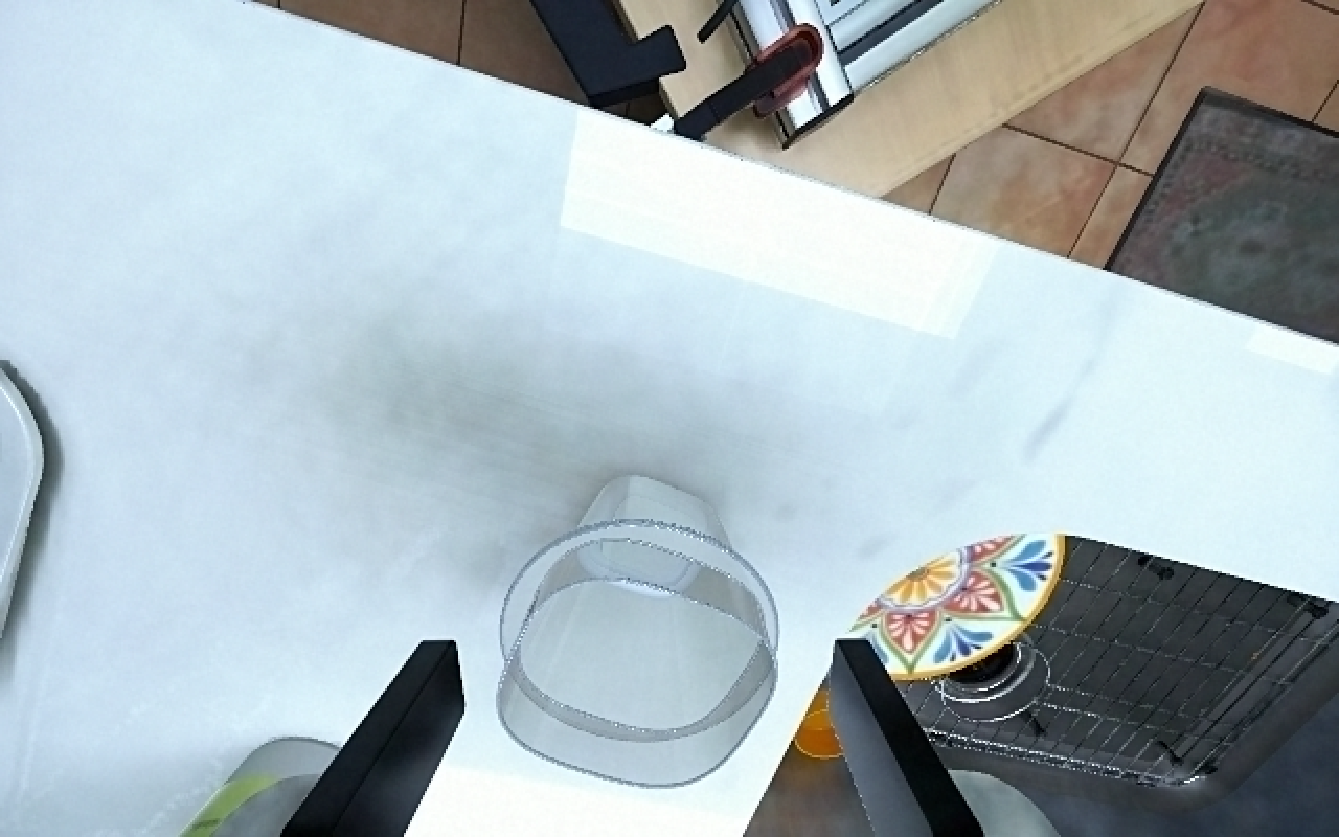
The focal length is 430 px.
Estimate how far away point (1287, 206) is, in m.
0.940
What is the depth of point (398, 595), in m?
0.173
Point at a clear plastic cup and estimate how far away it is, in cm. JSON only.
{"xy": [632, 630], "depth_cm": 15.3}
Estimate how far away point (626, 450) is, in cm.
15.2
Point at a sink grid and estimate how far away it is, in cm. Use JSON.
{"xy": [1204, 768], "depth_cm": 53.1}
